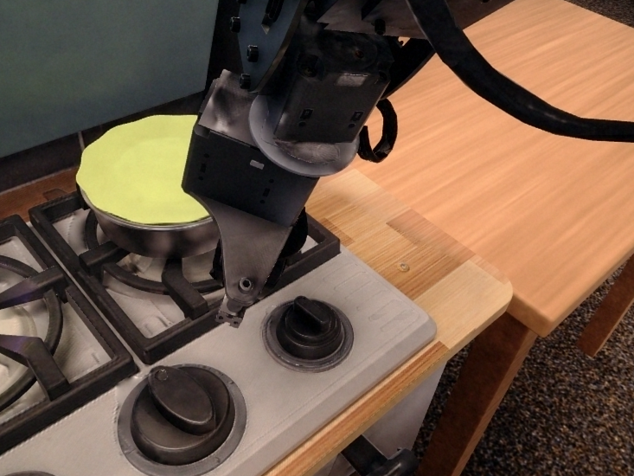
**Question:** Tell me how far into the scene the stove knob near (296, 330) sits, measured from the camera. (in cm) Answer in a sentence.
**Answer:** The image puts the stove knob near (296, 330) at a depth of 30.3 cm.

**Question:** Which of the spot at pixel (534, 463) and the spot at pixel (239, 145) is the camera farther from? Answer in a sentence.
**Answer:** Out of the spot at pixel (534, 463) and the spot at pixel (239, 145), the one further from the camera is the spot at pixel (534, 463).

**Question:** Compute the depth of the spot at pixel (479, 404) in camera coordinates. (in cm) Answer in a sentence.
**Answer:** The camera sees the spot at pixel (479, 404) at a depth of 51.6 cm.

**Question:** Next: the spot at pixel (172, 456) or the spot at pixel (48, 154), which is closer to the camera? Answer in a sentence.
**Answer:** For the spot at pixel (172, 456) versus the spot at pixel (48, 154), closer to the camera is the spot at pixel (172, 456).

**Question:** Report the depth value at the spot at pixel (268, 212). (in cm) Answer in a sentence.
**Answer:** The distance between the lens and the spot at pixel (268, 212) is 22.3 cm.

